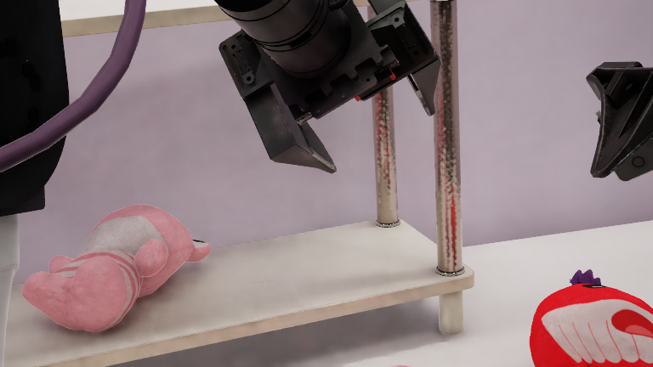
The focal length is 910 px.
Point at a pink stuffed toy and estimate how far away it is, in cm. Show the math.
Pixel: (117, 245)
Opposite edges: (48, 316), (178, 220)
Span in the image = √((178 − 48)² + (316 − 220)²) = 162 px
Physical span ≈ 15.4 cm
Distance from the camera = focal length × physical span ÷ span in the image = 910 × 15.4 ÷ 162 = 86.5 cm
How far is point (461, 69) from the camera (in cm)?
109.4
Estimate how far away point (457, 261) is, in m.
0.89
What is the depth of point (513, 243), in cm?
114.2
